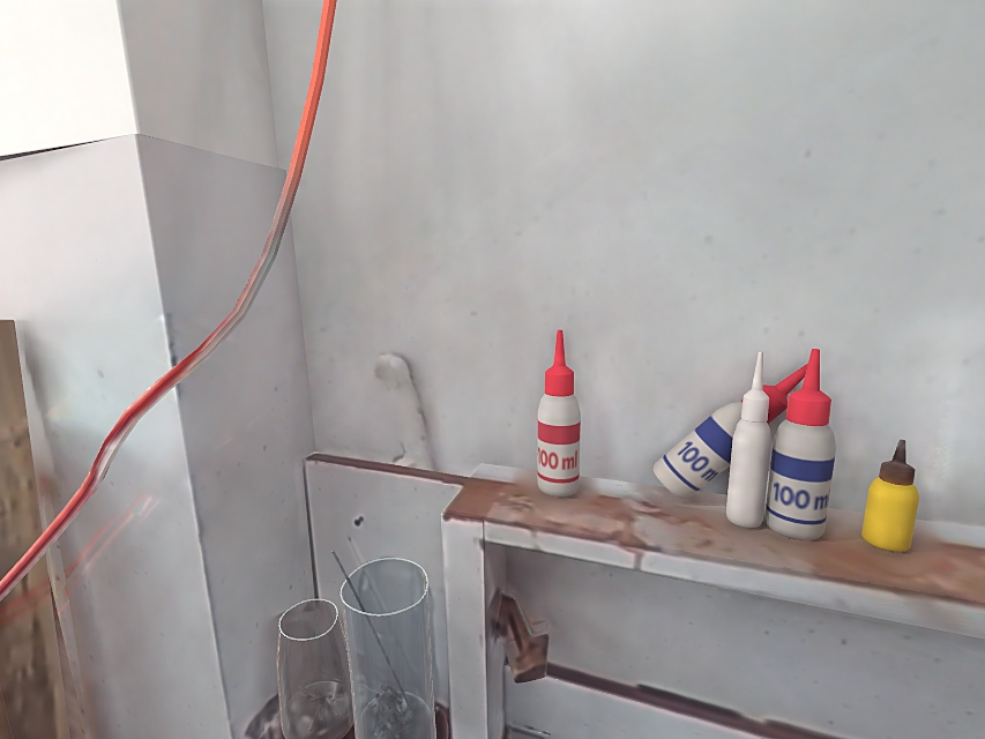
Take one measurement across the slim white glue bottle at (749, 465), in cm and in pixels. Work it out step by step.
Real span ≈ 8.5 cm
Edge pixels: (744, 527), (753, 422)
Span in the image = √((753 − 744)² + (527 − 422)²) = 105 px
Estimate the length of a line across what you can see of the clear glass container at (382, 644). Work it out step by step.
Real span ≈ 7.6 cm
Edge pixels: (346, 646), (430, 642)
Span in the image = √((430 − 346)² + (646 − 642)²) = 84 px
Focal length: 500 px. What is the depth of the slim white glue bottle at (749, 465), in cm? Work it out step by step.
Distance from the camera = focal length × real span / span in the image = 500 × 8.5 / 105 = 40.5 cm
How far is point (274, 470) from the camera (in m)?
0.56
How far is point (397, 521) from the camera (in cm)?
53.4
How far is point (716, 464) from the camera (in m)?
0.41
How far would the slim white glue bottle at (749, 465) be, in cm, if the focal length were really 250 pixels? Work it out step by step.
Distance from the camera = focal length × real span / span in the image = 250 × 8.5 / 105 = 20.2 cm
